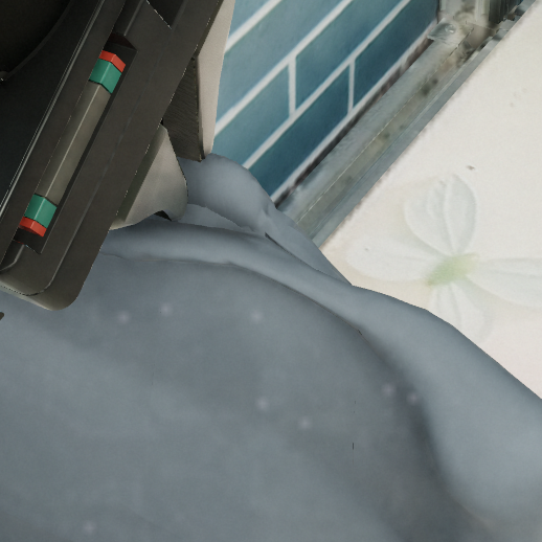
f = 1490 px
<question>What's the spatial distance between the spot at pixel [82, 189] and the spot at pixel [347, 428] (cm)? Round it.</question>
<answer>13 centimeters</answer>
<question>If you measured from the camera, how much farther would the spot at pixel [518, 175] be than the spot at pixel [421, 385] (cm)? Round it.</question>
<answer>44 centimeters</answer>
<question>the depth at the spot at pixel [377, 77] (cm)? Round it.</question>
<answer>85 centimeters</answer>
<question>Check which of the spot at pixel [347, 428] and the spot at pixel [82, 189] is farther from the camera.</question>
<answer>the spot at pixel [347, 428]</answer>
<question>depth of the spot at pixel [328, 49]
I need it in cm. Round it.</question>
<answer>78 centimeters</answer>
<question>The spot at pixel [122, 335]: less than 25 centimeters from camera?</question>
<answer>no</answer>
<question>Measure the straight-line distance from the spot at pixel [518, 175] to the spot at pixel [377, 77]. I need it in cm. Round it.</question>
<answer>14 centimeters</answer>
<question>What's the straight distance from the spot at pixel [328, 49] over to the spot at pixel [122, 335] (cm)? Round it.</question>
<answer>45 centimeters</answer>
